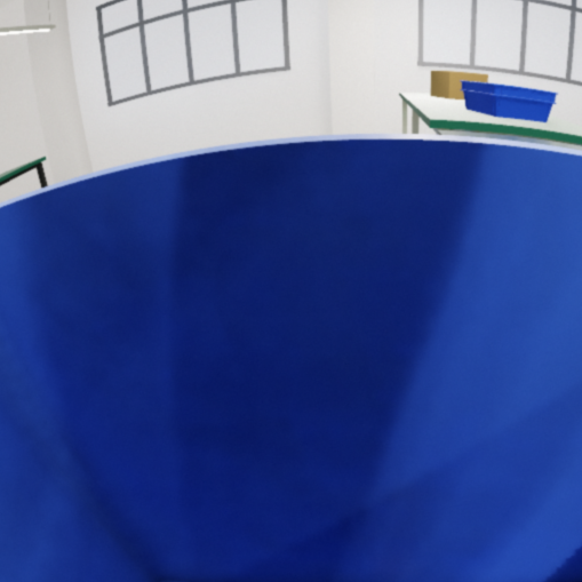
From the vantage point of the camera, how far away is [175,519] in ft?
0.353

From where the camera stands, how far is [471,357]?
69 mm

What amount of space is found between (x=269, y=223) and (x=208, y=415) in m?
0.042

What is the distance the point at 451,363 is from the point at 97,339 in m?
0.066

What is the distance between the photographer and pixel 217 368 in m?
0.080

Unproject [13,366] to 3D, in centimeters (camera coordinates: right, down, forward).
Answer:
(-6.5, 1.2, 8.8)

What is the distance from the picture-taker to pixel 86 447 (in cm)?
9.8

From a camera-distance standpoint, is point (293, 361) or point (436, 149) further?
point (293, 361)

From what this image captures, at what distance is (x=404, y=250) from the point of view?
0.063 meters

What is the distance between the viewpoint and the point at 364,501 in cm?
9.1

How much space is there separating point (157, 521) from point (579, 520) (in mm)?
119

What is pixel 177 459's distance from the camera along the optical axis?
94 mm

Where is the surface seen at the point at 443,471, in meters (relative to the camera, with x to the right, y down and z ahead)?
(0.032, 0.038, 0.083)

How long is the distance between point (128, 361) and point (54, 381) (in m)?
0.023

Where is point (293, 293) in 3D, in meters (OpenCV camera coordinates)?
(0.000, 0.000, 0.070)

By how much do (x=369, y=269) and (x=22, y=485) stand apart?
0.305ft

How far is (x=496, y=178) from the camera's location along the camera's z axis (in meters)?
0.056

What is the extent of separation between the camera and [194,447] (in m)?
0.091

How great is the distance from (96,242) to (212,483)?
61mm
